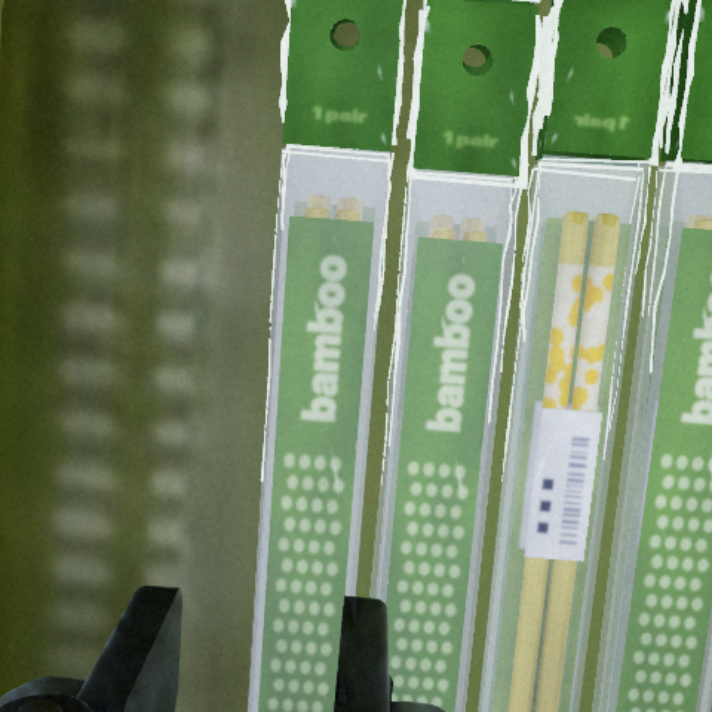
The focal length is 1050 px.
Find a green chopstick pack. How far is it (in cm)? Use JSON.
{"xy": [333, 338], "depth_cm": 23.9}
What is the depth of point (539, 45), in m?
0.225
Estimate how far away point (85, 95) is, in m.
0.250
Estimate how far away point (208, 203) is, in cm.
25.4
